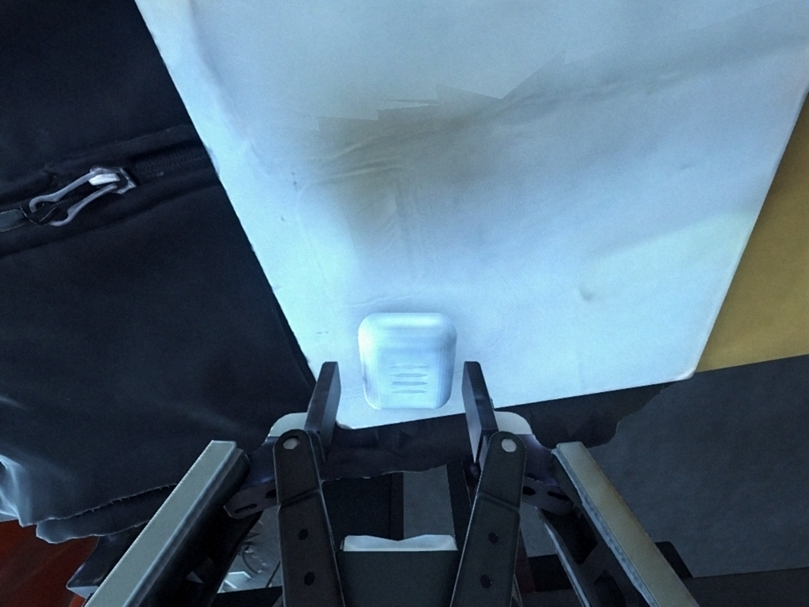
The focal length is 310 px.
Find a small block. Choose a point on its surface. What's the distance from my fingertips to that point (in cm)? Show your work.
Where the fingertips would meet: at (400, 370), depth ≈ 15.0 cm
Small block: at (408, 378), depth ≈ 13.6 cm
Forward = object depth − fingertip depth = 13.6 − 15.0 = -1.4 cm
Right of the fingertips ≈ 0.3 cm
Down from the fingertips ≈ 0.1 cm
Total distance = √(forward² + right² + down²) = √((-1.4)² + 0.3² + 0.1²) = 1.4 cm
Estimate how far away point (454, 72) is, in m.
0.097
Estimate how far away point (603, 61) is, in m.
0.096
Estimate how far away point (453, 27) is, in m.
0.091
